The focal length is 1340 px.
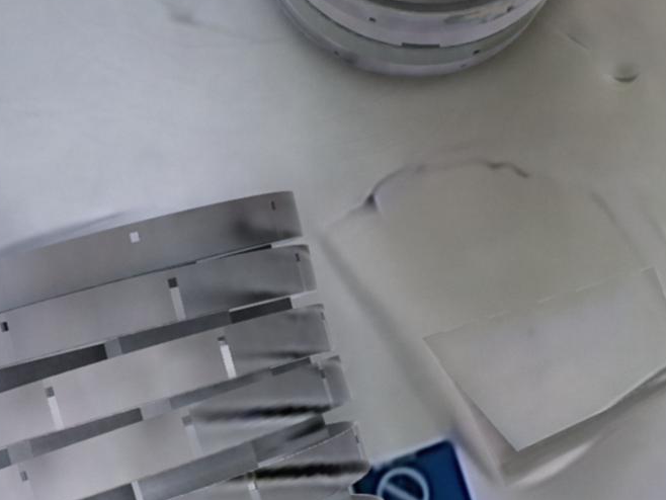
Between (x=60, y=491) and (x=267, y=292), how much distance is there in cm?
7.2

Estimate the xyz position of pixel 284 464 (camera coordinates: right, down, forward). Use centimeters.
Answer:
(-1.2, 5.3, 33.3)

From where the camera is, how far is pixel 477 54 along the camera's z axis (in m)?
0.45

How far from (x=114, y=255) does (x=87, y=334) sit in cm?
2.1

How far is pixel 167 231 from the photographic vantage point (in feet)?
1.11

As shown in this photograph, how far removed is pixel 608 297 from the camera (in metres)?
0.45

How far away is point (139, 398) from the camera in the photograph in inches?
12.93

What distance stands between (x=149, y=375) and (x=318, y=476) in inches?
1.97

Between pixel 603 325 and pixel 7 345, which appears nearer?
pixel 7 345

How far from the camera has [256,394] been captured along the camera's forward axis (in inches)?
13.20

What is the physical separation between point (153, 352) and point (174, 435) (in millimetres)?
21

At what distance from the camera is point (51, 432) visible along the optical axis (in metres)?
0.33

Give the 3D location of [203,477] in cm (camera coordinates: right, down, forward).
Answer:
(-3.2, 5.6, 33.2)

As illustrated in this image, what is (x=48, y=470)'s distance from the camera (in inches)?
12.99

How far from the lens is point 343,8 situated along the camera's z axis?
16.49 inches

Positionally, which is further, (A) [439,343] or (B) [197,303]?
(A) [439,343]
